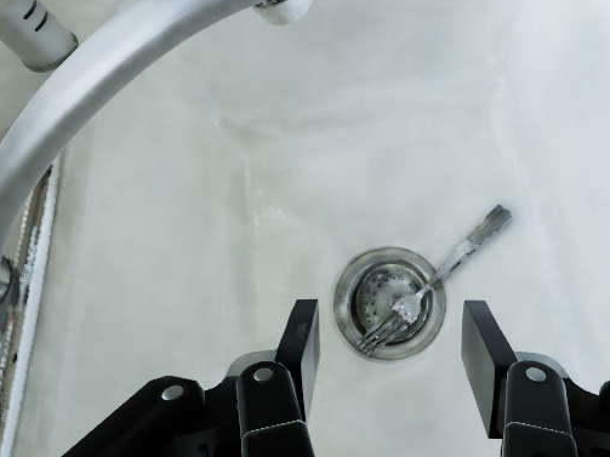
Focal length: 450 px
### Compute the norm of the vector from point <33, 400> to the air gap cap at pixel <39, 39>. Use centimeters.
25.8 cm

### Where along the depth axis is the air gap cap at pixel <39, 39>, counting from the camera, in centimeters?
36.7 cm

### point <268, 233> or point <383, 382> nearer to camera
point <383, 382>

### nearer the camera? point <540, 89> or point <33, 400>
point <33, 400>

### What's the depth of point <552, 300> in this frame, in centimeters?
40.4 cm

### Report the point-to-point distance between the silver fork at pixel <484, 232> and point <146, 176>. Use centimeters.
32.5 cm

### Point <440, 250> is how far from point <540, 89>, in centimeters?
18.9 cm

